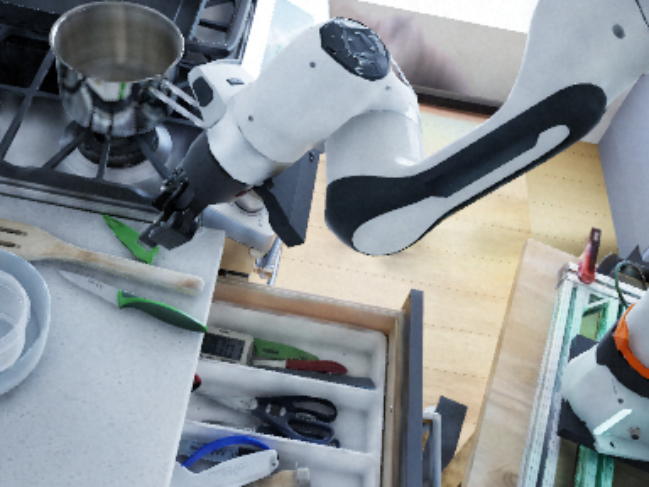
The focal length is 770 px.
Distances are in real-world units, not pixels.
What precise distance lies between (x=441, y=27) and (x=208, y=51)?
1.531 meters

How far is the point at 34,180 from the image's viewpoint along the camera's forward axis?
38.29 inches

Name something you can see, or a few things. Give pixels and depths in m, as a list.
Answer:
- open drawer [404, 454]: 0.928 m
- wooden utensil [43, 247]: 0.931 m
- stainless steel pot [112, 73]: 1.103 m

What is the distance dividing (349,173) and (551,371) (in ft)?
2.059

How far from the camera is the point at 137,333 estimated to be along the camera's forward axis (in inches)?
35.37

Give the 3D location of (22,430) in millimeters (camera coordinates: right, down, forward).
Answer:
(-320, 198, 800)

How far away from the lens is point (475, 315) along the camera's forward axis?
2163mm

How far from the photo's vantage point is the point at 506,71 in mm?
2621

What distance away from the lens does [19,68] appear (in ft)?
3.871

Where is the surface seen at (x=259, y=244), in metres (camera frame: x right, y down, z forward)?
(-0.089, 0.001, 1.041)

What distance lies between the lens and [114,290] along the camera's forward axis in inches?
36.26

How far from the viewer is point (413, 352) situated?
1009 mm

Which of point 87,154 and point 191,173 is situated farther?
point 87,154

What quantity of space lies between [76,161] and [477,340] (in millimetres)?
1344

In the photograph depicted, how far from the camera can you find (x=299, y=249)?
2.189 m

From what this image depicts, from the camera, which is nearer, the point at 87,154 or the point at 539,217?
the point at 87,154

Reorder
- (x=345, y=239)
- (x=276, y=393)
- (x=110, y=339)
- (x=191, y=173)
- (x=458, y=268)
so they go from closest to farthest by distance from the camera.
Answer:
1. (x=345, y=239)
2. (x=191, y=173)
3. (x=110, y=339)
4. (x=276, y=393)
5. (x=458, y=268)

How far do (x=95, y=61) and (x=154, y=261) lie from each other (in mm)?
332
